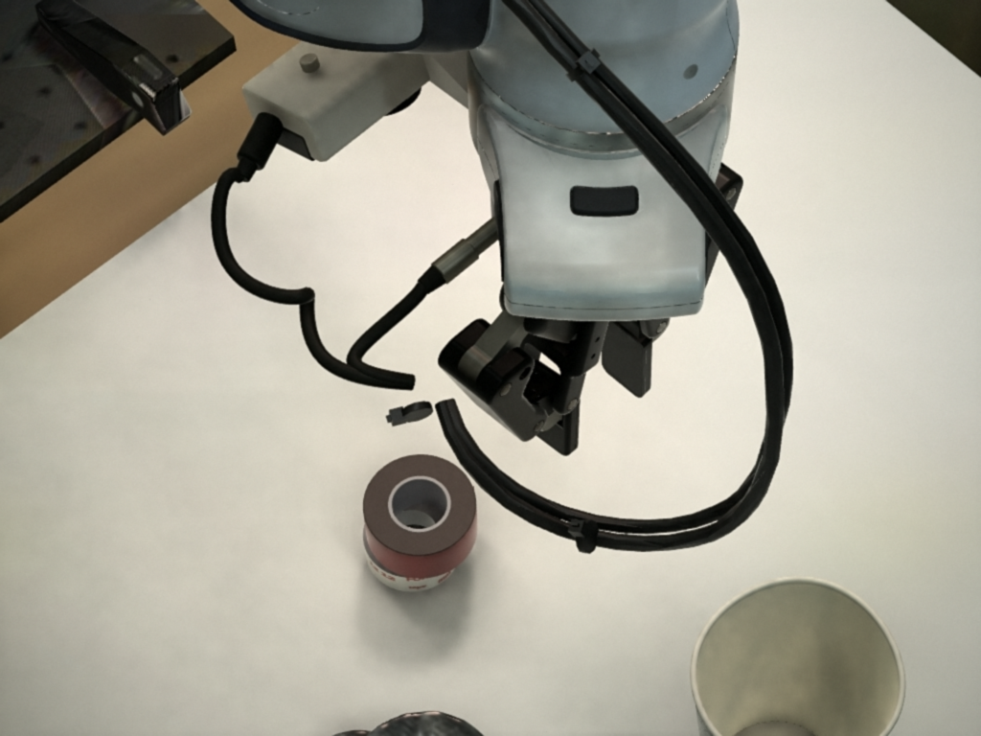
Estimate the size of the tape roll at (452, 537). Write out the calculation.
Physical size ≈ 5.8 cm
Opposite edges: (417, 454), (423, 578)
Size in pixels = √((423 − 417)² + (578 − 454)²) = 124 px
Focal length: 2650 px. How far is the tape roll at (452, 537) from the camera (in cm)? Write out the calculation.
Depth = focal length × physical size / size in pixels = 2650 × 5.8 / 124 = 124.0 cm
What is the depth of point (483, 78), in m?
0.842
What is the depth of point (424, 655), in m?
1.240
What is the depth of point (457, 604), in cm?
125.3
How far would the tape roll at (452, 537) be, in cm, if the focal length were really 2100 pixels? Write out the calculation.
Depth = focal length × physical size / size in pixels = 2100 × 5.8 / 124 = 98.2 cm
